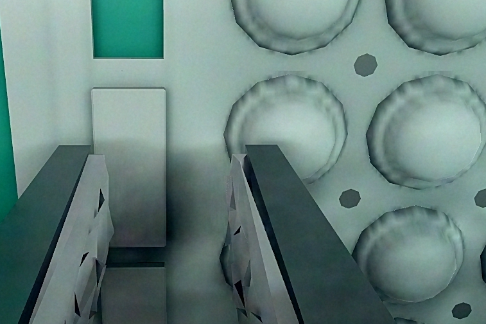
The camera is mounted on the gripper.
- On which side, left or right, of the fingers is pixel (x=261, y=78)? Reply in plain English.
- Relative to the end effector, pixel (x=261, y=78) falls on the right.
- how far forward must the claw go to be level with pixel (x=261, y=78)
Report lengths in mm. Reply in plain English.
- The approach depth from the fingertips to pixel (x=261, y=78) is about 13mm.
